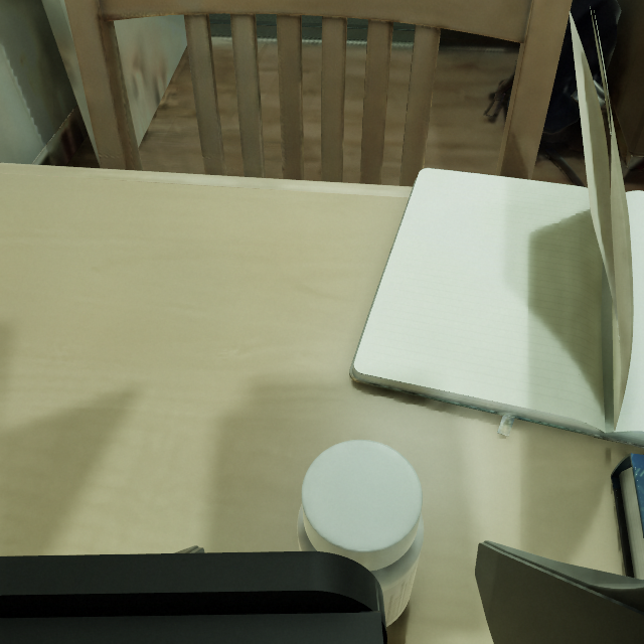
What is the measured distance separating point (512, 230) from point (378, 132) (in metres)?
0.280

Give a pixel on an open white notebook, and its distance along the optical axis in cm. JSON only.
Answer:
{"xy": [565, 335], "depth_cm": 37.1}

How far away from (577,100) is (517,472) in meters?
1.640

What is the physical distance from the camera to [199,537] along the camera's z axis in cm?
31.0

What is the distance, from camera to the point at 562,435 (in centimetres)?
34.2

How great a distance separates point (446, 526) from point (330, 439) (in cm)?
7.6

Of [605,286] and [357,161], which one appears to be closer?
[605,286]

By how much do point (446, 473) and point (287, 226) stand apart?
222mm

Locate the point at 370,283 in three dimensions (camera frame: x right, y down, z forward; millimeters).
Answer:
(33, -26, 423)

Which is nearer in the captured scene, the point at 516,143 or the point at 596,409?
the point at 596,409

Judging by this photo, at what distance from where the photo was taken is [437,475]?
328 millimetres

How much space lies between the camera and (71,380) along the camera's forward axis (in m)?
0.376

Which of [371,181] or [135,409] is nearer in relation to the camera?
[135,409]

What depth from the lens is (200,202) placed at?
1.596 feet

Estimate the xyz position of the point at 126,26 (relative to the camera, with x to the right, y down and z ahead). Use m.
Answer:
(-0.552, -0.832, 1.756)

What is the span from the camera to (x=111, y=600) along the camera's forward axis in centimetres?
3.9

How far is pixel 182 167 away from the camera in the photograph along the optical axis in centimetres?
183.1

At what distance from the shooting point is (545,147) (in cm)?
184.9
